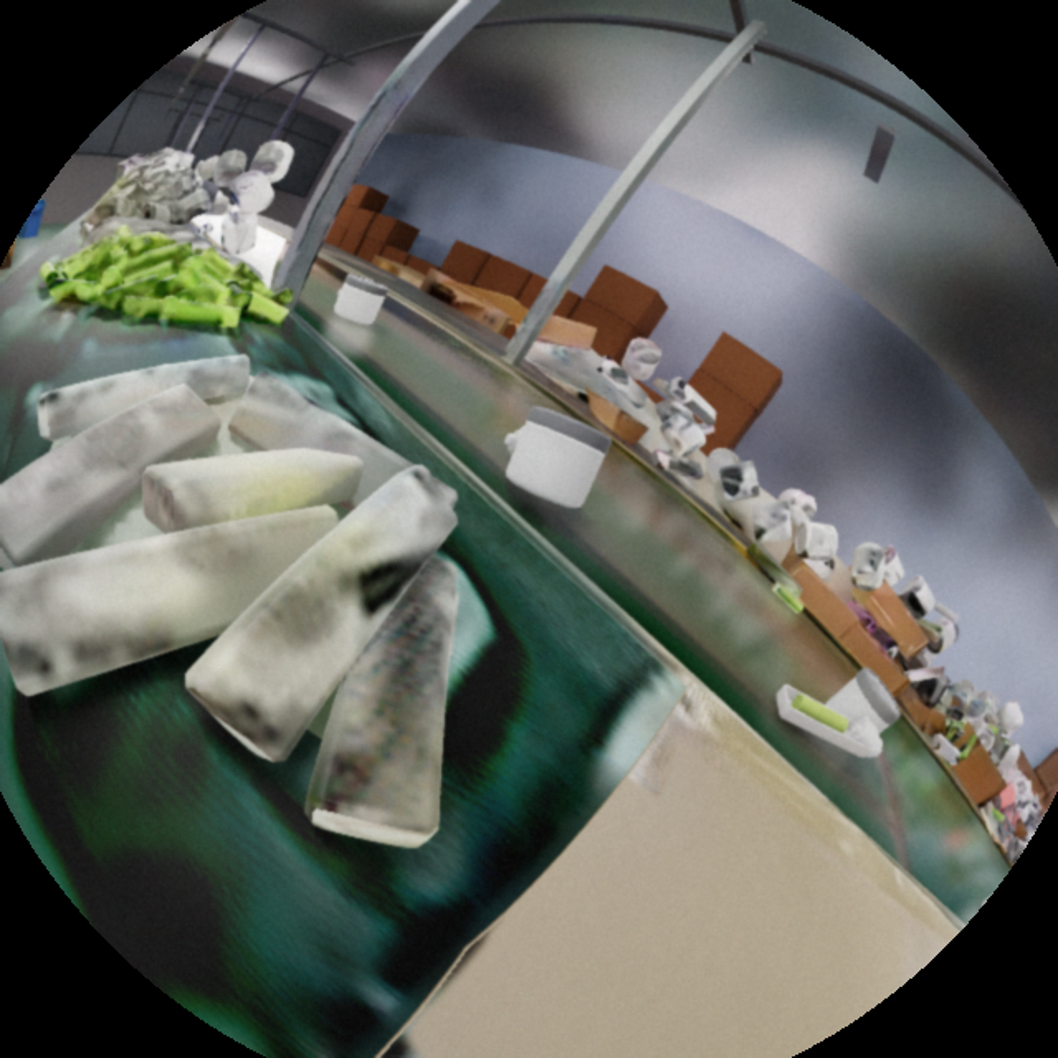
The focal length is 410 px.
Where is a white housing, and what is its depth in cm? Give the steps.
Location: (549, 467)
Opposite edges: (533, 494), (570, 416)
Span in the image = √((570 - 533)² + (494 - 416)²) = 86 px
Real span ≈ 5.2 cm
Distance = focal length · real span / span in the image = 410 · 5.2 / 86 = 24.8 cm
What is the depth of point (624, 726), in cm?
14.3
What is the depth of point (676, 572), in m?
0.32
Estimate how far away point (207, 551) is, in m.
0.08
